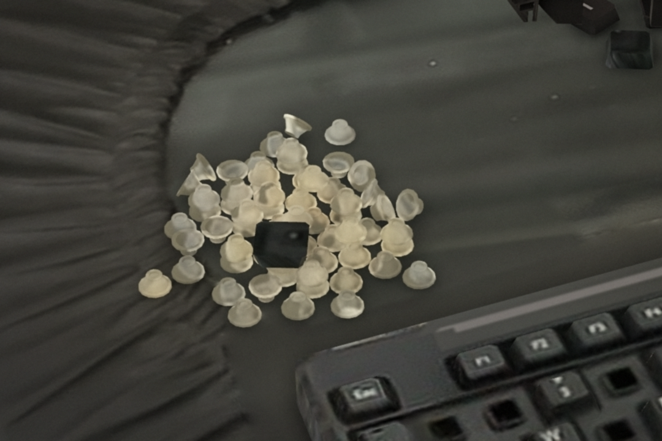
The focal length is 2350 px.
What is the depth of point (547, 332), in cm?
71.8
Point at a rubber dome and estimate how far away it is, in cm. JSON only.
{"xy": [311, 272], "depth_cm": 75.6}
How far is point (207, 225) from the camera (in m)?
0.781
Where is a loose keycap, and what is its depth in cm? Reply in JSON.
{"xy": [271, 253], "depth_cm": 75.2}
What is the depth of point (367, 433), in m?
0.686
